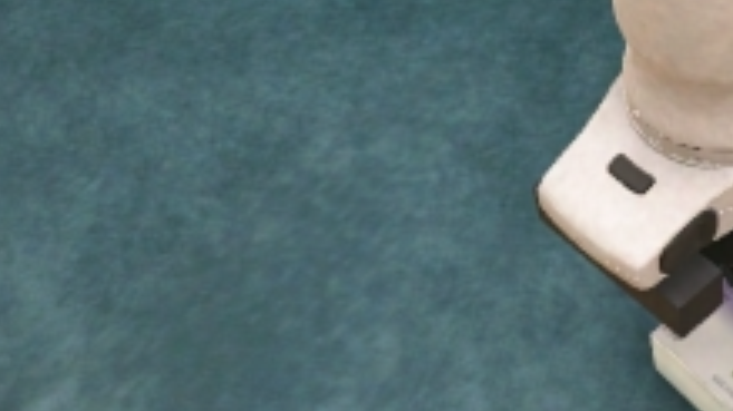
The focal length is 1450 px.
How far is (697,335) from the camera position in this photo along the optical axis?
0.745 m

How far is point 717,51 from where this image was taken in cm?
51.1

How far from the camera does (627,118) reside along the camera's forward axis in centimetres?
59.1

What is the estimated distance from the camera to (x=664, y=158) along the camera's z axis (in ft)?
1.891

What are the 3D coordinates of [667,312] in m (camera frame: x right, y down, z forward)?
(0.124, 0.044, 0.588)

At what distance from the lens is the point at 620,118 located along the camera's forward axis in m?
0.593

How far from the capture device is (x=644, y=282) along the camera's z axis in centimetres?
57.3

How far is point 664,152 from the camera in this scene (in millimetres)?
575

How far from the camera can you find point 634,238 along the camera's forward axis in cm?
56.9

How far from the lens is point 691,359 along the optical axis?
2.424 feet
